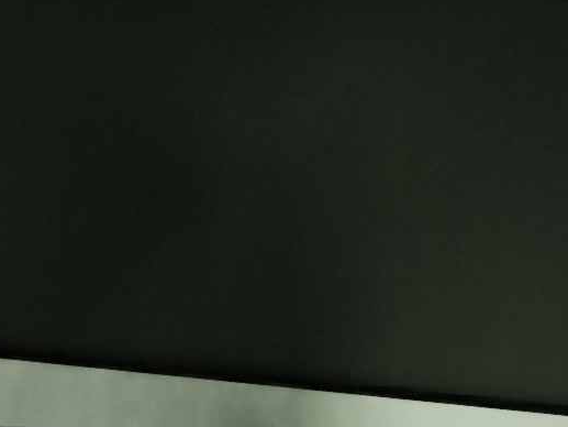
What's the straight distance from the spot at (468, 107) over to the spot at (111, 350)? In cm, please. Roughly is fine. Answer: 17
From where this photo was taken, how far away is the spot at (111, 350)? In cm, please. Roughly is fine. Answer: 17
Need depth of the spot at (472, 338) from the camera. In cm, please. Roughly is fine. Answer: 18
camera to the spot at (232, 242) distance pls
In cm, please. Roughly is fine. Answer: 18
